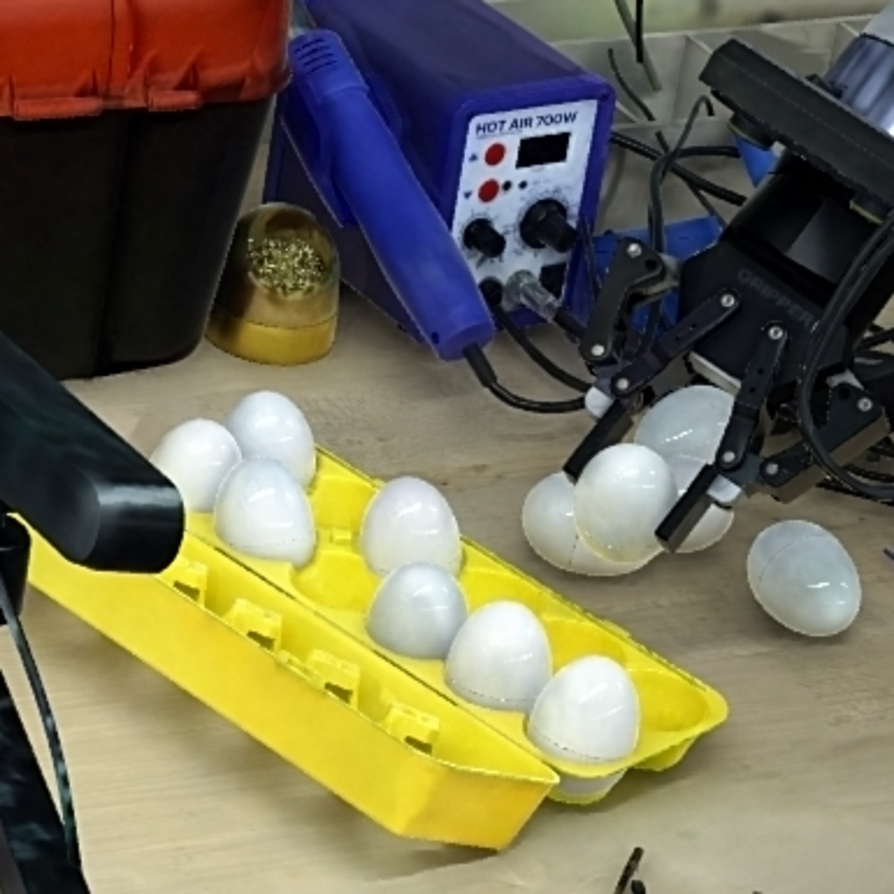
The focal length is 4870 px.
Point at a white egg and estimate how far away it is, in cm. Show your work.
Pixel: (632, 498)
Edge pixels: (603, 558), (644, 446)
Size in the image = √((644 − 603)² + (558 − 446)²) = 119 px
Physical size ≈ 5.3 cm
Depth = focal length × physical size ÷ size in the image = 4870 × 5.3 ÷ 119 = 216.9 cm
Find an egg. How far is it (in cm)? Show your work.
Pixel: (268, 498)
Edge pixels: (216, 495), (313, 520)
Size in the image = √((313 − 216)² + (520 − 495)²) = 100 px
Physical size ≈ 4.4 cm
Depth = focal length × physical size ÷ size in the image = 4870 × 4.4 ÷ 100 = 214.3 cm
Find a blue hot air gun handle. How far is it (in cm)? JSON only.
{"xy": [456, 296], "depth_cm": 232.5}
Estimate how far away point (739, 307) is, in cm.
208.0
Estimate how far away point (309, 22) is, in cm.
242.7
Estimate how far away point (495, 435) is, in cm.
235.7
